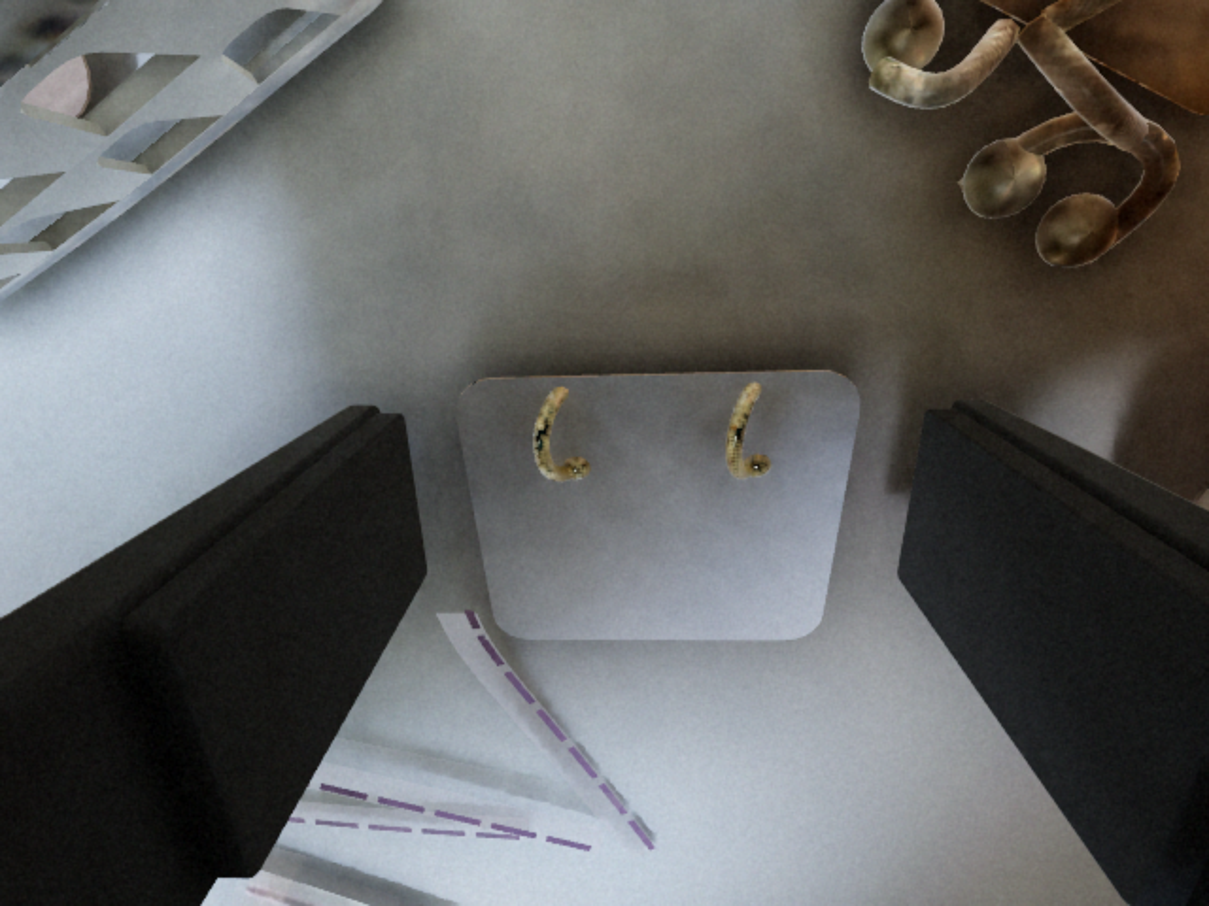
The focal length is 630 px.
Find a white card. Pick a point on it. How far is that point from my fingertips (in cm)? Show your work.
Where the fingertips would meet: at (658, 495), depth ≈ 7.7 cm
White card: at (752, 472), depth ≈ 8.1 cm
Ahead = object depth - fingertip depth = 8.1 - 7.7 = 0.4 cm
Right of the fingertips ≈ 1.2 cm
Down from the fingertips ≈ -0.3 cm
Straight-line distance = √(ahead² + right² + down²) = √(0.4² + 1.2² + (-0.3)²) = 1.3 cm
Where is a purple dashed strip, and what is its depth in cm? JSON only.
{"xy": [539, 725], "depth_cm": 10.7}
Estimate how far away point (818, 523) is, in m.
0.085
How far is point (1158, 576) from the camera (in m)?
0.039
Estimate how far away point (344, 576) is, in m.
0.059
